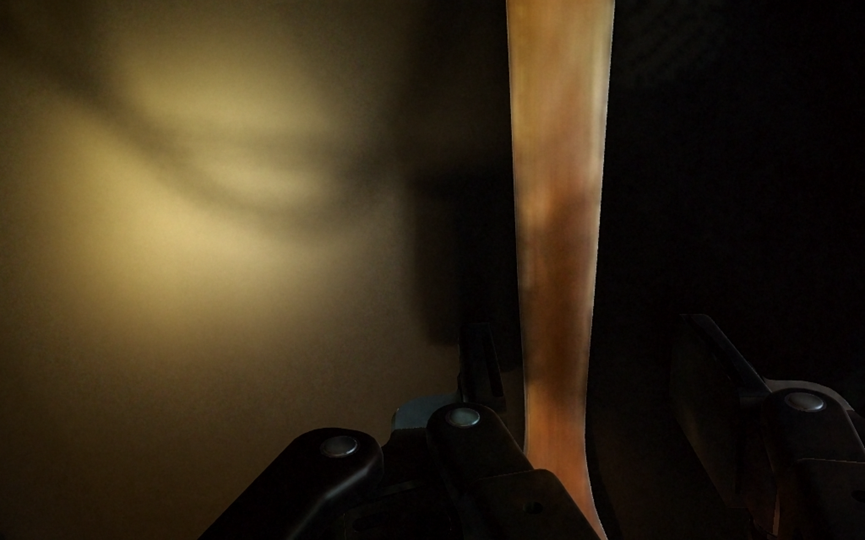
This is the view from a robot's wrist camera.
lateral/vertical alignment correction for pixel (238, 59)
In centimeters, please.
Answer:
6.9 cm to the left, 6.0 cm up
Left or right of the claw is pixel (351, 132)?
Answer:
left
What's the camera depth reading for pixel (852, 359), in centimeters?
Answer:
roughly 18.3 cm
Which way to pixel (852, 359) from the tool tip, left or right?
Answer:
right
